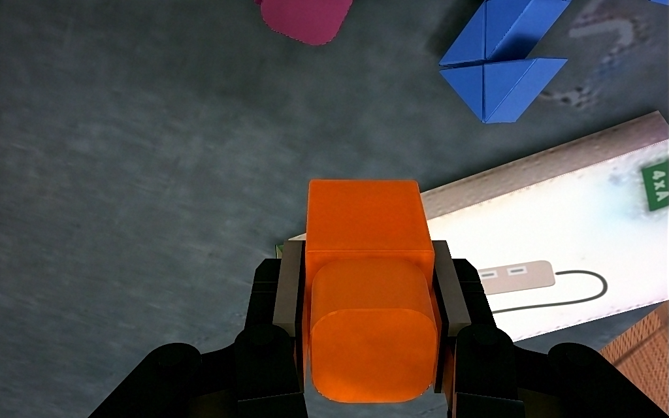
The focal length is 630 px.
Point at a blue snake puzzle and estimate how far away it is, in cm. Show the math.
Pixel: (498, 32)
Endpoints: (473, 15), (549, 80)
Size in pixels = sqrt((549 - 473)^2 + (80 - 15)^2) = 100 px
Physical size ≈ 3.9 cm
Depth = focal length * physical size / size in pixels = 630 * 3.9 / 100 = 24.6 cm
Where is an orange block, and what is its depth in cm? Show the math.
Pixel: (345, 231)
Endpoints: (306, 292), (431, 288)
Size in pixels = sqrt((431 - 306)^2 + (292 - 288)^2) = 125 px
Physical size ≈ 3.1 cm
Depth = focal length * physical size / size in pixels = 630 * 3.1 / 125 = 15.6 cm
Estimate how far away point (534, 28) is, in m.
0.241
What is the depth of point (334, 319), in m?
0.135
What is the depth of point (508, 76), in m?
0.236
